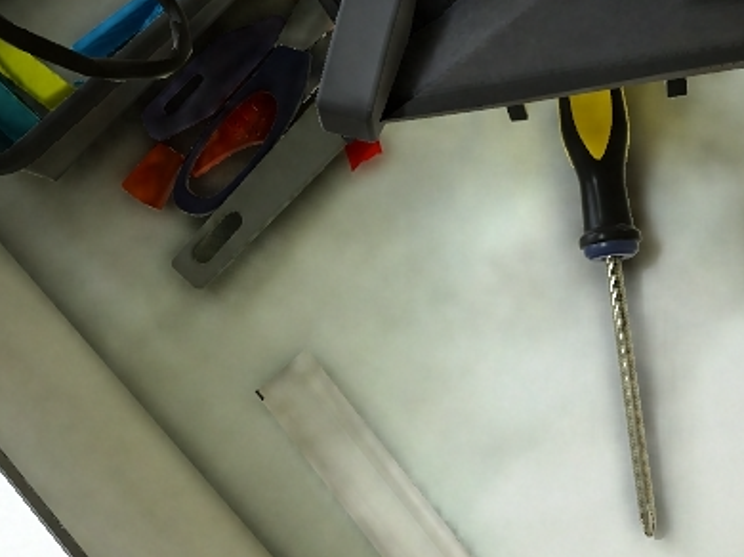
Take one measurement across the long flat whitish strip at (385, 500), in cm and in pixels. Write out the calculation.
Physical size ≈ 2.6 cm
Edges: (356, 523), (411, 480)
Apparent size = √((411 - 356)² + (523 - 480)²) = 70 px
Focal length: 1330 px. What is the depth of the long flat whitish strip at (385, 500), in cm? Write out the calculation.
Distance from the camera = focal length × physical size / apparent size = 1330 × 2.6 / 70 = 49.4 cm
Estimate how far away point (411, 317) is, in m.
0.527
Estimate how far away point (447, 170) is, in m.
0.542
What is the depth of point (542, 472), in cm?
50.3
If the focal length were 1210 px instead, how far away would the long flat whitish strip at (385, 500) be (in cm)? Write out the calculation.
Distance from the camera = focal length × physical size / apparent size = 1210 × 2.6 / 70 = 44.9 cm
